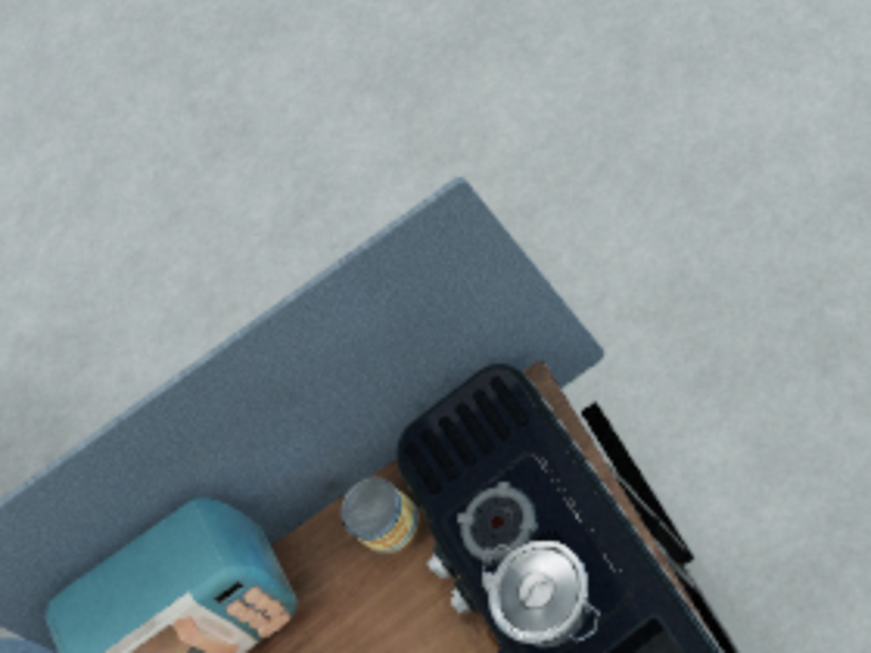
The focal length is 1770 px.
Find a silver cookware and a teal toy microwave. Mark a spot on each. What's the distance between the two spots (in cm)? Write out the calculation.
Silver cookware: at (555, 589), depth ≈ 171.3 cm
Teal toy microwave: at (169, 573), depth ≈ 179.3 cm
Difference in the image plane ≈ 39.5 cm
Depth difference = 179.3 − 171.3 = 8.0 cm
Total distance = √(difference in the image plane² + depth difference²) = √(39.5² + 8.0²) = 40.3 cm
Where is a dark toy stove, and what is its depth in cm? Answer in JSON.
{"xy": [480, 458], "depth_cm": 186.9}
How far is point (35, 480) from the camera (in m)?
1.703
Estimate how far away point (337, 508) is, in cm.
194.4
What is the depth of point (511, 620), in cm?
171.5
